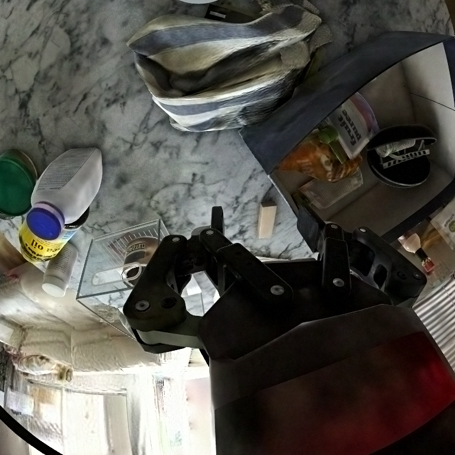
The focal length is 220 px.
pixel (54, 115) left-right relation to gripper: Left
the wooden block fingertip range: 213 mm
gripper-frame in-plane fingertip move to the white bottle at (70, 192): Left by 176 mm, then up by 18 mm
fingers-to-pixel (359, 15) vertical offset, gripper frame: Up by 248 mm
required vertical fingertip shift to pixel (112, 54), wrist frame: Up by 162 mm
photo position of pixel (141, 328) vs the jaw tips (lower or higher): Lower
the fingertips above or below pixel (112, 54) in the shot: Below
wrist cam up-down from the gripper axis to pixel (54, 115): Up by 105 mm
